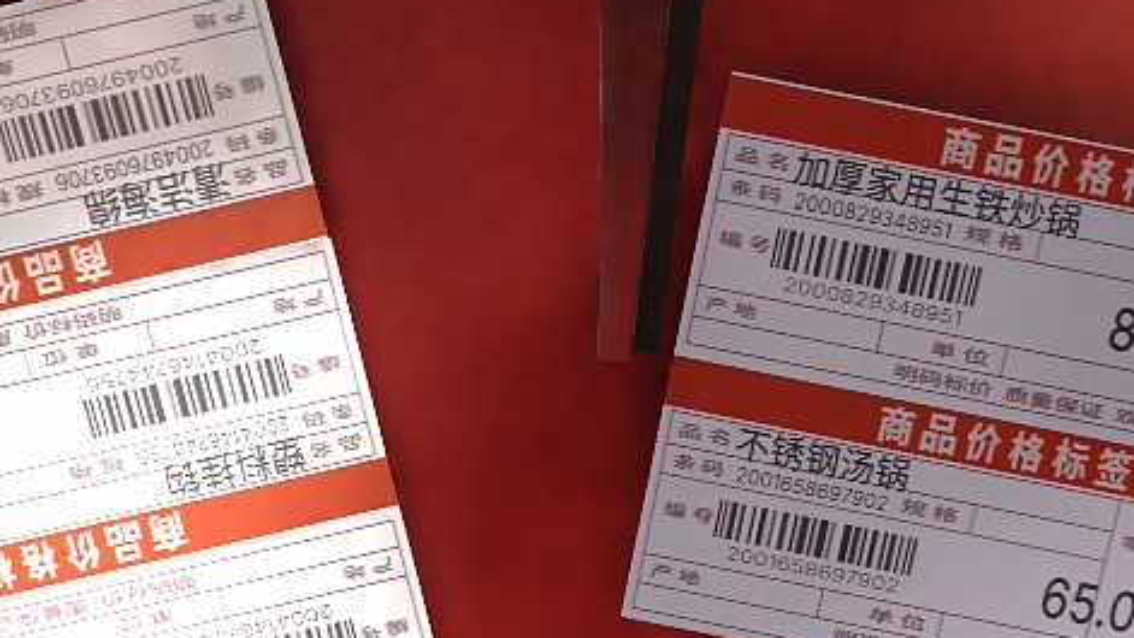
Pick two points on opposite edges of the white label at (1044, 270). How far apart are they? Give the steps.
Physical size ≈ 3.8 cm
Edges: (1016, 418), (1071, 137)
Size in pixels = √((1071 − 1016)² + (418 − 137)²) = 286 px
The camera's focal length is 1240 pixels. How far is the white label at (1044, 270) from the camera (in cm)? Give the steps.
Distance = focal length × physical size ÷ size in pixels = 1240 × 3.8 ÷ 286 = 16.5 cm
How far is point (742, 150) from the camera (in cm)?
16.6
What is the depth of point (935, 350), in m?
0.17
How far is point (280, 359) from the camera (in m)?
0.17
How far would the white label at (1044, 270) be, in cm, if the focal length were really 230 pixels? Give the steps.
Distance = focal length × physical size ÷ size in pixels = 230 × 3.8 ÷ 286 = 3.1 cm
